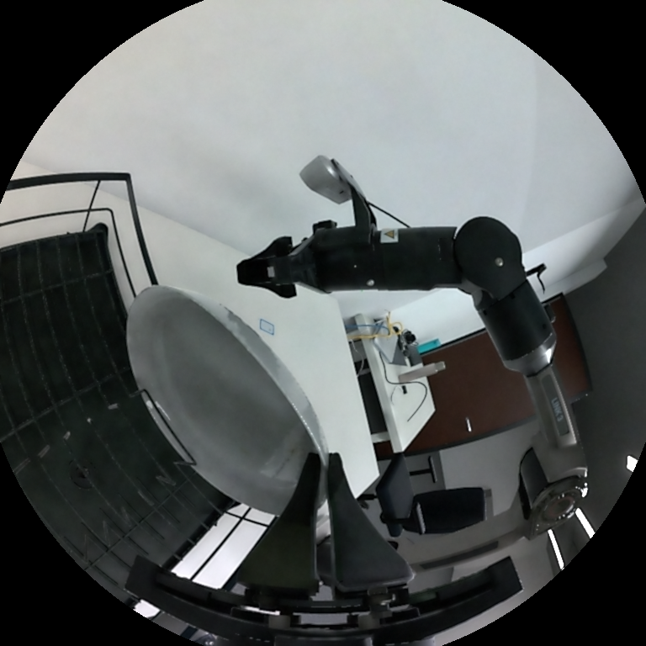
1. What's the 3D distance the flask at (431, 368) to the black dish rack at (134, 209)?
112.9 centimeters.
2. Need to know the nearer one: the black dish rack at (134, 209) or the flask at (431, 368).
The black dish rack.
3. Need to know if pixel (555, 270) is further from the camera than pixel (510, 345).
Yes.
4. What's the distance from my viewpoint to pixel (213, 330)?
11.8 centimeters.
5. how far away is pixel (277, 211) from the camera in this shot
40.0 centimeters.
6. Nearer to camera: pixel (322, 377), or pixel (518, 342)?
Pixel (518, 342).
7. If I drew a straight line from pixel (555, 270) to pixel (213, 330), how long would it be?
186.3 centimeters.
8. Could you estimate how far pixel (299, 441) is from the camera?
11.9 centimeters.
